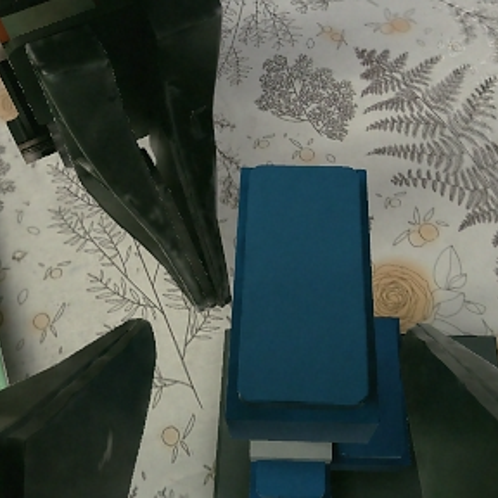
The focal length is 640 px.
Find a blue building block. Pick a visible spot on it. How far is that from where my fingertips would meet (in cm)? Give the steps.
Where the fingertips would meet: pixel (275, 310), depth ≈ 14.0 cm
Blue building block: pixel (312, 362), depth ≈ 13.3 cm
Ahead = object depth - fingertip depth = 13.3 - 14.0 = -0.7 cm
Right of the fingertips ≈ 0.7 cm
Down from the fingertips ≈ 1.0 cm
Distance = sqrt(ahead^2 + right^2 + down^2) = sqrt((-0.7)^2 + 0.7^2 + 1.0^2) = 1.4 cm
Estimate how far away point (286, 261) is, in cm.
14.4
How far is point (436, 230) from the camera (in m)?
0.342
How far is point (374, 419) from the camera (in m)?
0.132
